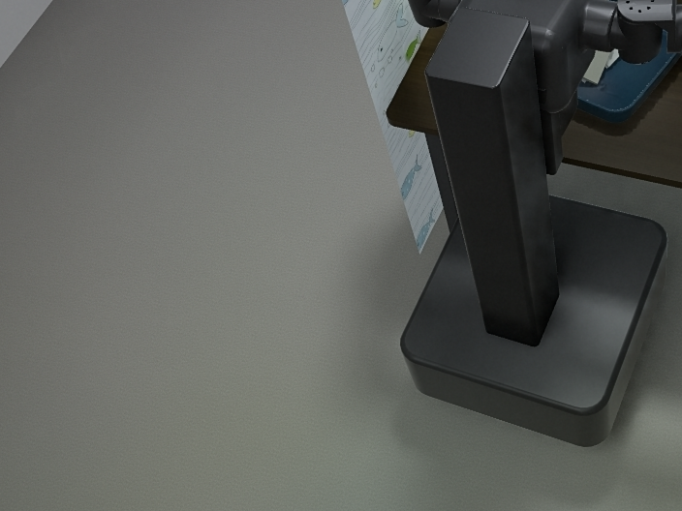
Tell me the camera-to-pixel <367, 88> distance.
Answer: 12.5 feet
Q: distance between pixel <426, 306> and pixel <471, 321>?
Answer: 0.4 feet
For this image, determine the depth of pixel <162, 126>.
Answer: 12.9 feet
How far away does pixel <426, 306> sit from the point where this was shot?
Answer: 9.4 feet
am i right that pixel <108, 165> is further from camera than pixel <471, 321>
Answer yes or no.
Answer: yes
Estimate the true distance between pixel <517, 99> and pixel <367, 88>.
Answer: 6.0 feet
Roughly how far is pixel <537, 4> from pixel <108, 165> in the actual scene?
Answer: 7.2 feet
